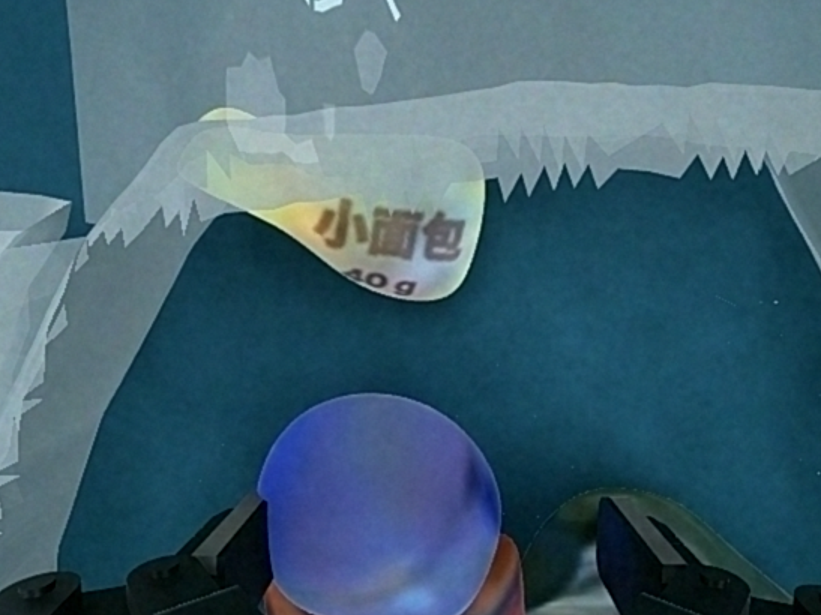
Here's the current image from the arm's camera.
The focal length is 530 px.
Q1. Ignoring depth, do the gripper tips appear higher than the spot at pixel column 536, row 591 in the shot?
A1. Yes.

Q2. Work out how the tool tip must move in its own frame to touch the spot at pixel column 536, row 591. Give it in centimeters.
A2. Travel 3.0 centimeters to the right, 2.9 centimeters down and 1.1 centimeters forward.

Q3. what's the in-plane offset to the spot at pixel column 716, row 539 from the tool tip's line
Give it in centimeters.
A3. 8.4 centimeters to the right and 1.2 centimeters down.

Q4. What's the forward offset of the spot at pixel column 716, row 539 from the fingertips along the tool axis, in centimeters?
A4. The spot at pixel column 716, row 539: 1.1 centimeters.

